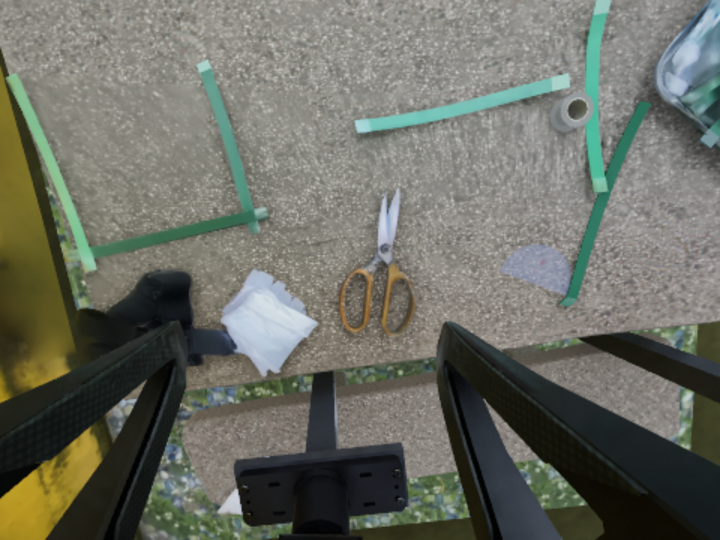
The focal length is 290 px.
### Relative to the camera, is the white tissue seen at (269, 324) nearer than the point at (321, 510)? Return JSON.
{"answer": false}

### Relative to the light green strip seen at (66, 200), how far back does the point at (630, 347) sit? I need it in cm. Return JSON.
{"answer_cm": 30}

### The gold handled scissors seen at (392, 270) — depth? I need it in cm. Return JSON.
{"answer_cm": 41}

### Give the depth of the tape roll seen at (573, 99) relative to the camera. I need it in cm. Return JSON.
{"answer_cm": 40}

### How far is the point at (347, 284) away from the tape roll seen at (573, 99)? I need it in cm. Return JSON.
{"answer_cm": 36}

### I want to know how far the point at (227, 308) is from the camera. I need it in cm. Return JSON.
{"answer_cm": 40}

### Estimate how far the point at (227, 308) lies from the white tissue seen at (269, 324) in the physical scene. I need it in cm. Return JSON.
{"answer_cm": 7}

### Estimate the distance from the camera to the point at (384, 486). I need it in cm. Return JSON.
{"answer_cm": 36}

